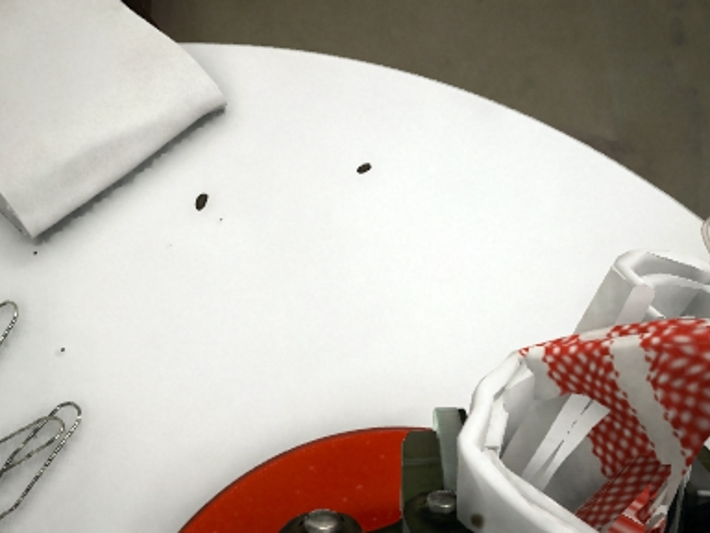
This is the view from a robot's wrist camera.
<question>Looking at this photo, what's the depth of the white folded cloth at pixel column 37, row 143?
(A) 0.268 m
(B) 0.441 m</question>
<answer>B</answer>
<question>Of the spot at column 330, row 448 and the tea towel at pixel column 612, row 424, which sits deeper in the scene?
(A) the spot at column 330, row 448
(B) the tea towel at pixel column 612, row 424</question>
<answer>A</answer>
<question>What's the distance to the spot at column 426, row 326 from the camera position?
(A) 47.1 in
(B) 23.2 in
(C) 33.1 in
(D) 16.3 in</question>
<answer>D</answer>
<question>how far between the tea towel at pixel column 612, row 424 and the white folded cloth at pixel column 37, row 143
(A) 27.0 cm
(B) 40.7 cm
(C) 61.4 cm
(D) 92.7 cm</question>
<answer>B</answer>
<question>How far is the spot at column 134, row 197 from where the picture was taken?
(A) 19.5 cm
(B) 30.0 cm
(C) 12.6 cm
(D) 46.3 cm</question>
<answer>D</answer>
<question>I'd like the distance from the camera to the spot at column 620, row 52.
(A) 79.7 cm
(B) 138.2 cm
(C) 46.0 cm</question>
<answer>B</answer>
